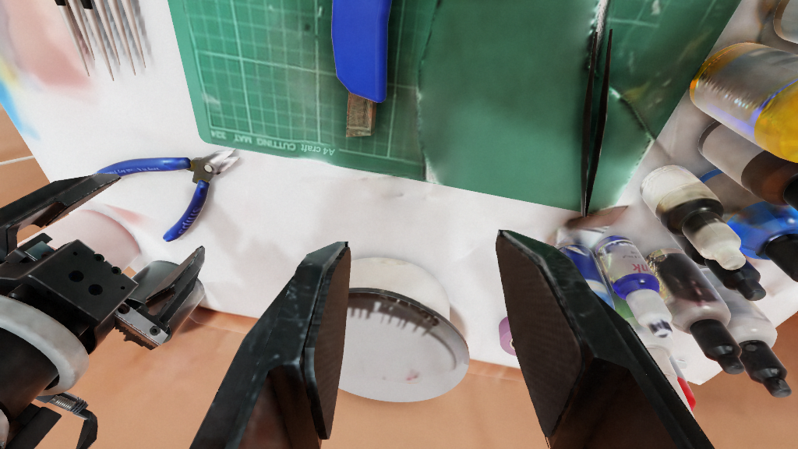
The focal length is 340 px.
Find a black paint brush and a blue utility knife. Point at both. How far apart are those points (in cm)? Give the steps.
Black paint brush: pixel (87, 8), depth: about 20.9 cm
Blue utility knife: pixel (363, 61), depth: about 19.1 cm
Difference in the image plane: about 17.4 cm
Depth difference = 20.9 - 19.1 = 1.8 cm
Distance = sqrt(difference in the image plane^2 + depth difference^2) = sqrt(17.4^2 + 1.8^2) = 17.5 cm
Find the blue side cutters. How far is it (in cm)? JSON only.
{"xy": [204, 171], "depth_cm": 27.0}
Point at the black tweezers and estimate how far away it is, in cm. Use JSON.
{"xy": [584, 145], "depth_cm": 20.8}
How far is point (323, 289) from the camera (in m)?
0.07
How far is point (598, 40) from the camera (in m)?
0.18
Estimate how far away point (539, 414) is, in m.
0.07
